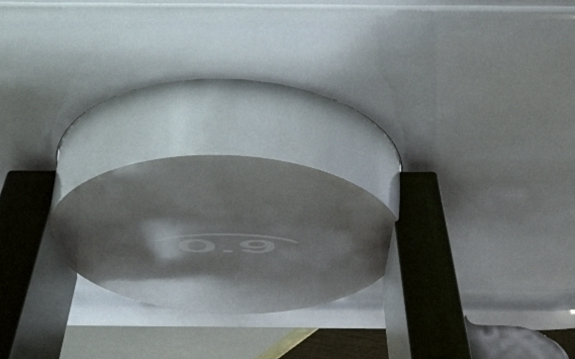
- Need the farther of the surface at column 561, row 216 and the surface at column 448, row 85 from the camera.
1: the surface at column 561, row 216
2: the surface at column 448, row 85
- 1
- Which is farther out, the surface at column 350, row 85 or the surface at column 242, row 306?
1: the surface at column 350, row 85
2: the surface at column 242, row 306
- 2
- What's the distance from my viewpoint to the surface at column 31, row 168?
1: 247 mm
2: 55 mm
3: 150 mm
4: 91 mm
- 3
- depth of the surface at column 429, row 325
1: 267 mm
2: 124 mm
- 2
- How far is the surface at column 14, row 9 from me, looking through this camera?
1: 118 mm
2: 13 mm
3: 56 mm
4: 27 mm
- 1
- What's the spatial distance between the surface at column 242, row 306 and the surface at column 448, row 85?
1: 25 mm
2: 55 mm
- 2
